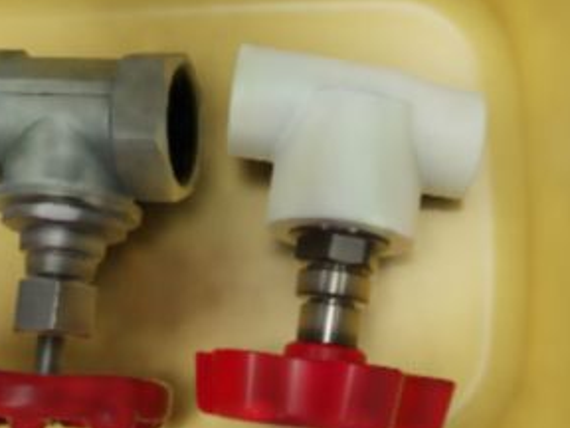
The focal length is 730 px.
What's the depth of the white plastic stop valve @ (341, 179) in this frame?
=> 17.0 cm
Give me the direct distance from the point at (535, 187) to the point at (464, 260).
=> 3.0 cm
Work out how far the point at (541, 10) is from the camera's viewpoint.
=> 17.5 cm
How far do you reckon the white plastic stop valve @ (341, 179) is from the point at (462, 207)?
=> 5.2 cm
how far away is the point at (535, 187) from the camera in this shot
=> 18.8 cm
